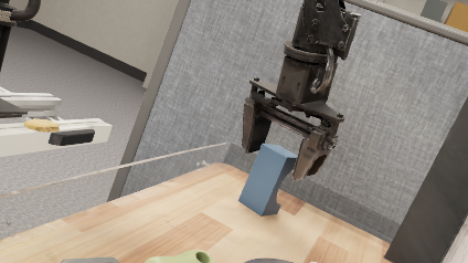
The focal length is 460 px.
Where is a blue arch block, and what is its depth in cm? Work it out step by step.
Pixel: (268, 172)
Endpoints: (255, 211), (282, 148)
Size in pixels = √((282 − 255)² + (211 − 148)²) = 69 px
Physical size ≈ 6.5 cm
Depth = focal length × physical size ÷ size in pixels = 460 × 6.5 ÷ 69 = 43.3 cm
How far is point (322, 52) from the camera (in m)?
0.366
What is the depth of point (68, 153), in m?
2.065
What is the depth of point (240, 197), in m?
0.442
